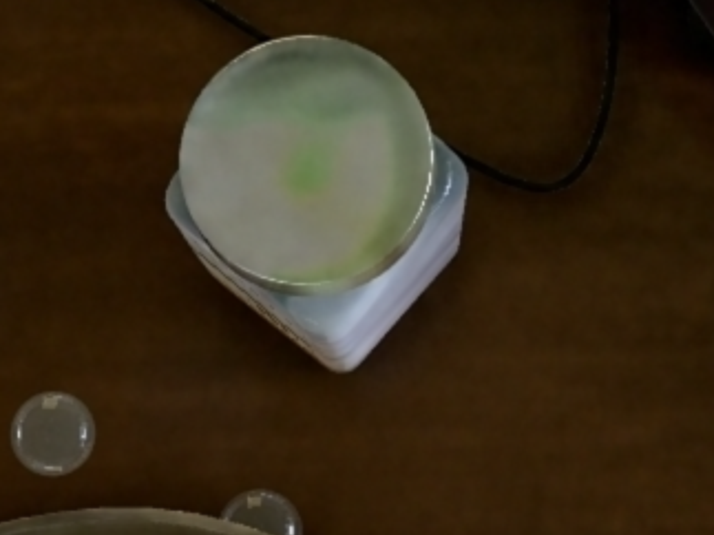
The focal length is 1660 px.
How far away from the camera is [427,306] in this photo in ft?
1.242

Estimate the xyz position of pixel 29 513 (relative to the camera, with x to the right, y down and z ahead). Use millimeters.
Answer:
(-74, 56, 375)

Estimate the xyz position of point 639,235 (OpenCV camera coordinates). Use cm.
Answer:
(6.5, -0.7, 37.9)

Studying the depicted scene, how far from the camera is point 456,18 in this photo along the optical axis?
0.388m

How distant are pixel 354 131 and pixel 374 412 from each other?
0.372ft

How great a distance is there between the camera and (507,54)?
1.267 feet

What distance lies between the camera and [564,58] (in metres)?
0.386

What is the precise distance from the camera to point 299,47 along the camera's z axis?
0.279 m

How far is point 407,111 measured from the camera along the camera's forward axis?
10.90 inches

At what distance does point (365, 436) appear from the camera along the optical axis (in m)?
0.375

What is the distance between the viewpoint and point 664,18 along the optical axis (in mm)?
386

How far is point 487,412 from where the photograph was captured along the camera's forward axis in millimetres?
374

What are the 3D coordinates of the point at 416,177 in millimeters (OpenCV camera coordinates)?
(10, -15, 275)
